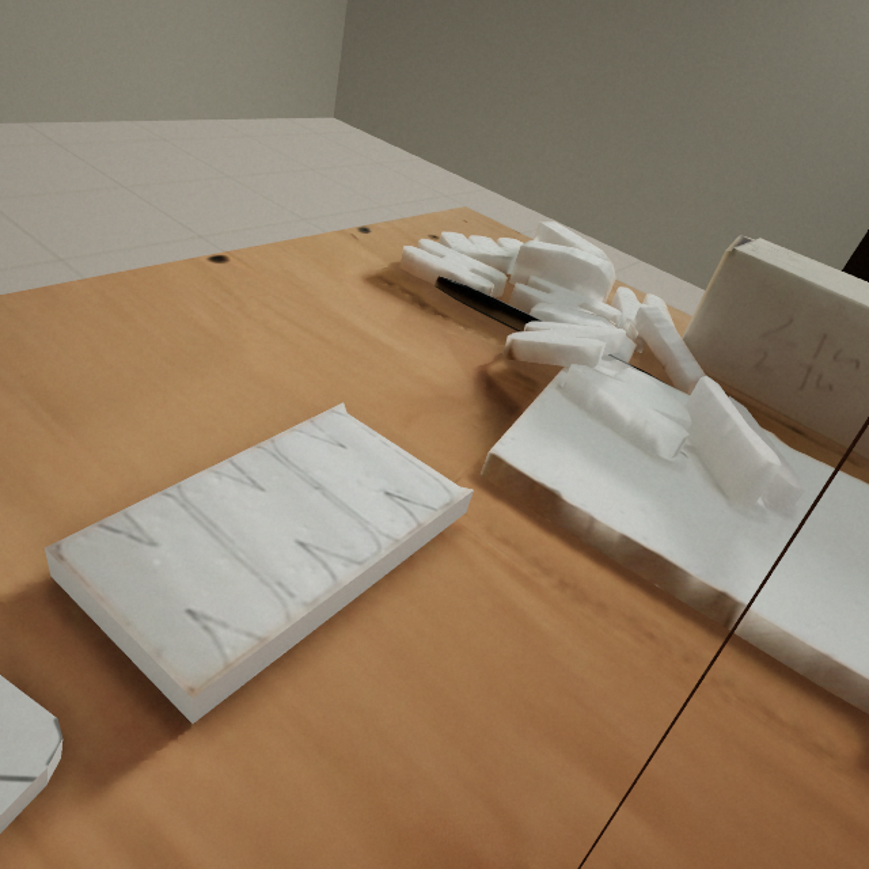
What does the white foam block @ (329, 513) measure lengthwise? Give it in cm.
About 11.3 cm.
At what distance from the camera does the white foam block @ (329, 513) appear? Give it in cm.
20.6 cm, roughly.
